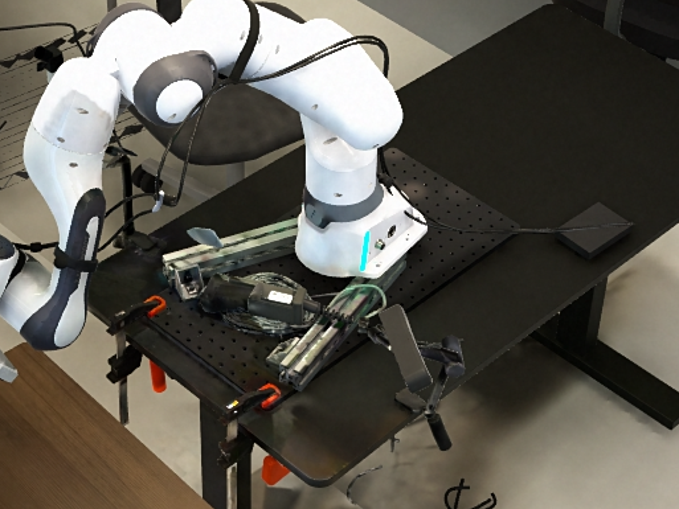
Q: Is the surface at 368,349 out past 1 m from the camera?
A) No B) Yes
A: B
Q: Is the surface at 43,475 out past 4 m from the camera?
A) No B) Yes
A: A
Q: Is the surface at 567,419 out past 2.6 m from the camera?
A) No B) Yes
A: B
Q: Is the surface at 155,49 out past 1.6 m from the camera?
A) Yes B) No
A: A
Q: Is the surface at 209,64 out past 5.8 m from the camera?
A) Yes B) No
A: B
